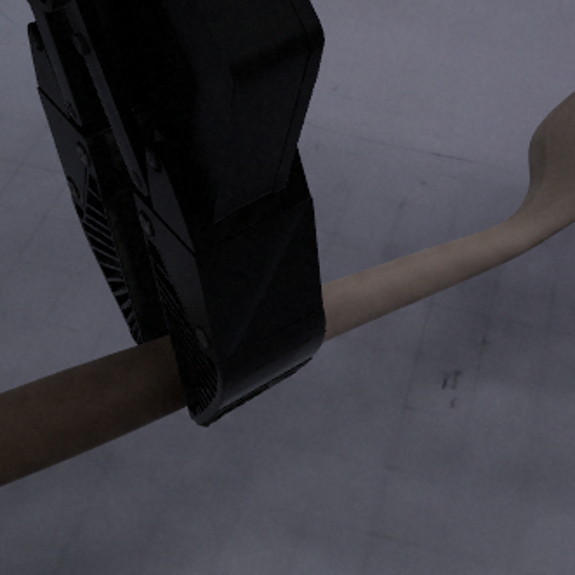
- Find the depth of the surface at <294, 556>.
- 28.2 centimetres.
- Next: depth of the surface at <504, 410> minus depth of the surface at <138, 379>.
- 8.5 centimetres.
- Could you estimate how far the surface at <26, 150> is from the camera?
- 40.0 centimetres.
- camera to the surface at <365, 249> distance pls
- 37.3 centimetres.
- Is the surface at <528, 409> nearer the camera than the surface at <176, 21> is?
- No.
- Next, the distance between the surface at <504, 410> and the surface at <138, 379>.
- 13.3 centimetres.
